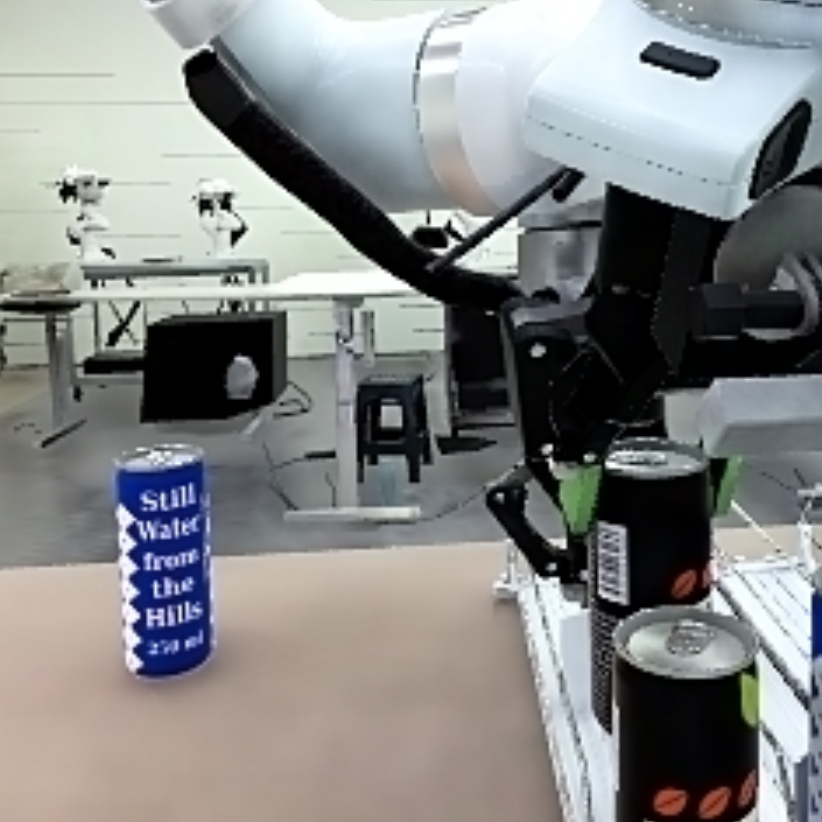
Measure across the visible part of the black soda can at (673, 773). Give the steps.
True span ≈ 5.1 cm
Edge pixels: (613, 773), (759, 773)
Apparent span = 759 - 613 = 146 px
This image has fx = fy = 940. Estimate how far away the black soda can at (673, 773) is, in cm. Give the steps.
Depth = focal length · true span / apparent span = 940 · 5.1 / 146 = 32.8 cm
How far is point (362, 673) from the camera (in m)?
0.580
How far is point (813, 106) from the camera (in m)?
0.252
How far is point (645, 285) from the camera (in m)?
0.312
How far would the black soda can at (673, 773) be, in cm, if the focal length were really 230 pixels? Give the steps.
Depth = focal length · true span / apparent span = 230 · 5.1 / 146 = 8.0 cm
